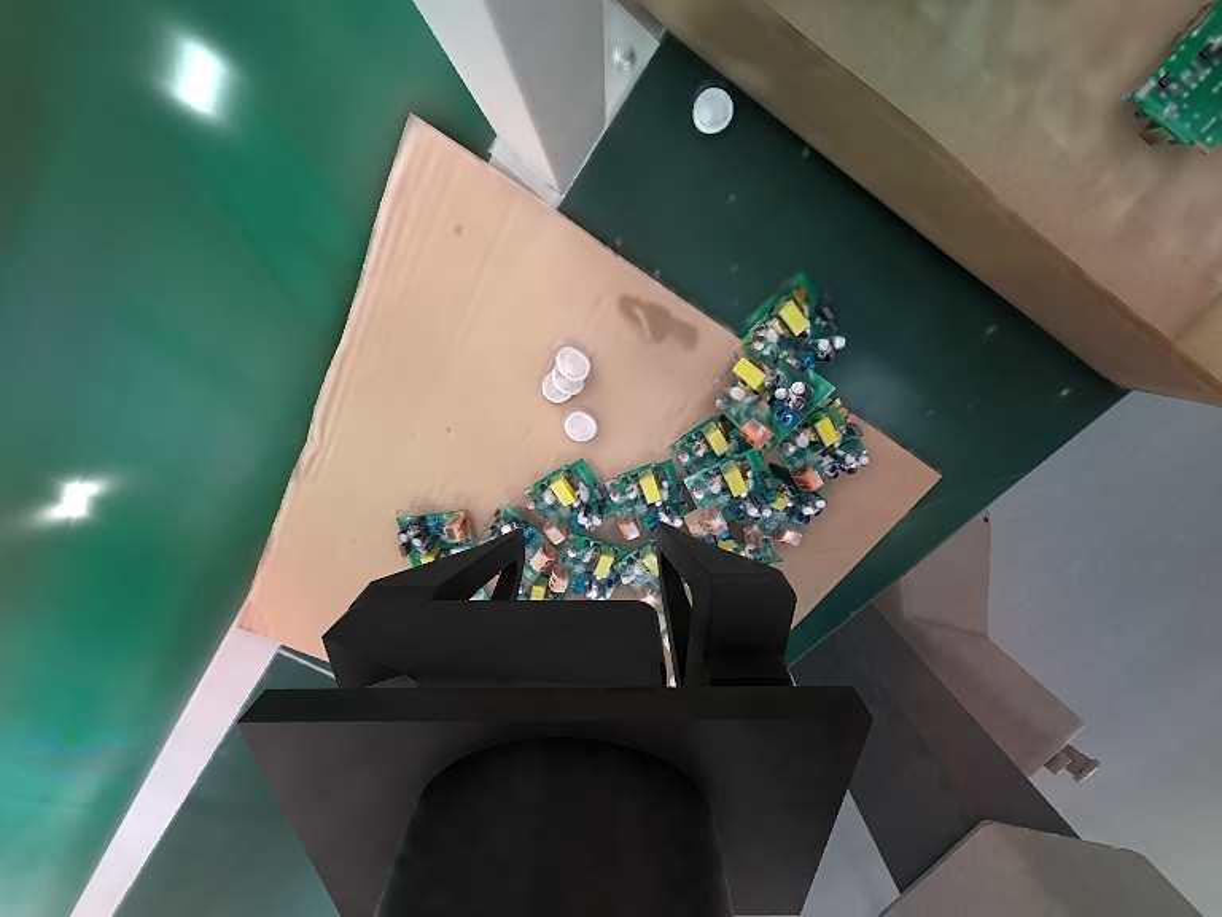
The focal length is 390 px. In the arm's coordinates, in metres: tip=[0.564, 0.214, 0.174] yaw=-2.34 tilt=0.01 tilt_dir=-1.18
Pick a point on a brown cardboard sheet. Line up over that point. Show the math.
Brown cardboard sheet: pixel (452, 438)
Spot straight below the gripper: (597, 459)
Error right in the image: about -0.093 m
Error up in the image: about 0.014 m
Image right, in the arm's axes = (cos(yaw), sin(yaw)) = (cos(-2.34), sin(-2.34)) = (-0.696, -0.718)
Image up, in the arm's axes = (-sin(yaw), cos(yaw)) = (0.718, -0.696)
Move = error right * image right + error up * image up = -0.093 * (-0.696, -0.718) + 0.014 * (0.718, -0.696) = (0.075, 0.057) m
New position = tip + move = (0.564, 0.214) + (0.075, 0.057) = (0.639, 0.271) m
Distance to move = sqrt(0.075^2 + 0.057^2) = 0.094 m
Lined up before the move (within 0.02 m)? 0.094 >= 0.02, so no
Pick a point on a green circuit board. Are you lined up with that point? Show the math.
Green circuit board: pixel (821, 456)
Spot straight below the gripper: (597, 459)
Error right in the image: about 0.144 m
Error up in the image: about 0.005 m
Image right, in the arm's axes = (cos(yaw), sin(yaw)) = (cos(-2.34), sin(-2.34)) = (-0.696, -0.718)
Image up, in the arm's axes = (-sin(yaw), cos(yaw)) = (0.718, -0.696)
Move = error right * image right + error up * image up = 0.144 * (-0.696, -0.718) + 0.005 * (0.718, -0.696) = (-0.097, -0.107) m
New position = tip + move = (0.564, 0.214) + (-0.097, -0.107) = (0.467, 0.107) m
Distance to move = sqrt((-0.097)^2 + (-0.107)^2) = 0.144 m
Lined up (within 0.02 m)? 0.144 >= 0.02, so no
